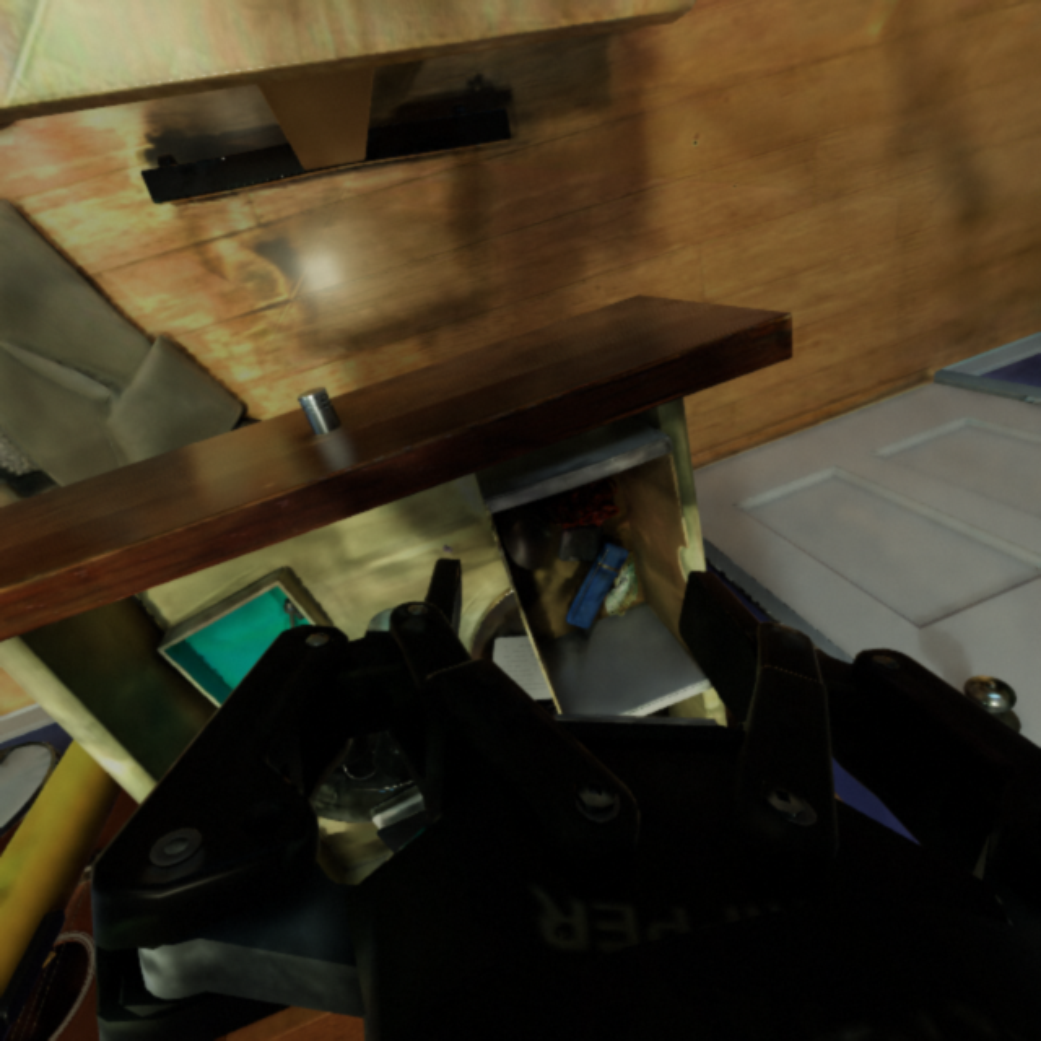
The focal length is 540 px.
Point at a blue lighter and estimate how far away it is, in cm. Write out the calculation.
Pixel: (578, 615)
Edges: (575, 624), (617, 546)
Size in the image = √((617 − 575)² + (624 − 546)²) = 89 px
Physical size ≈ 5.6 cm
Distance from the camera = focal length × physical size ÷ size in the image = 540 × 5.6 ÷ 89 = 34.0 cm
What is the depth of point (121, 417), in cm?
100.4
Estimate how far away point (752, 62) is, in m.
1.13
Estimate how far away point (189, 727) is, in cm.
29.1
